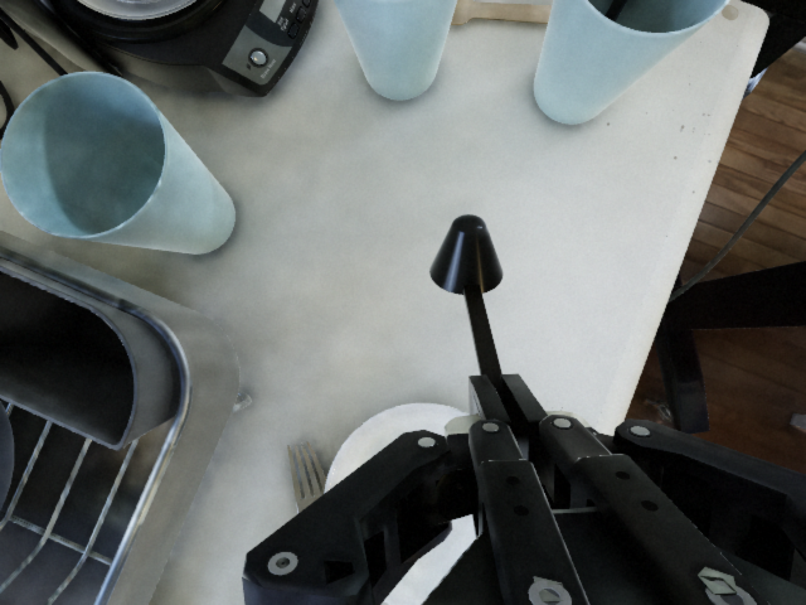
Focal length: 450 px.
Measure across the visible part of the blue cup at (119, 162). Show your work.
Physical size ≈ 8.4 cm
Edge pixels: (110, 242), (130, 81)
Size in pixels = √((130 - 110)² + (242 - 81)²) = 162 px
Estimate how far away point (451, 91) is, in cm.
36.1
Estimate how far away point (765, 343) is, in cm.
122.2
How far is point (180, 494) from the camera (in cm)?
26.2
